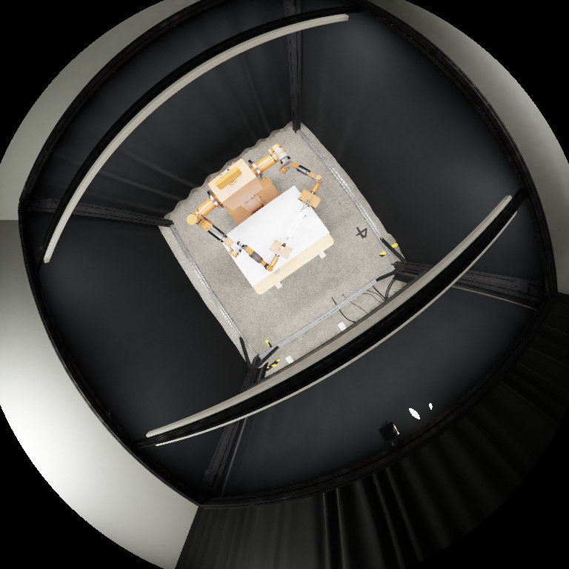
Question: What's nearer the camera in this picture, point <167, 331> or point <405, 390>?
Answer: Point <405, 390>.

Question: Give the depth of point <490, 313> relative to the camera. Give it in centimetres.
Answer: 78cm.

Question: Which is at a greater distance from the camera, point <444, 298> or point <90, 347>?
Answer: Point <444, 298>.

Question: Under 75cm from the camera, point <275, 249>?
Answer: Nope.

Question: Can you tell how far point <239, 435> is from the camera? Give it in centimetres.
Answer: 134cm.

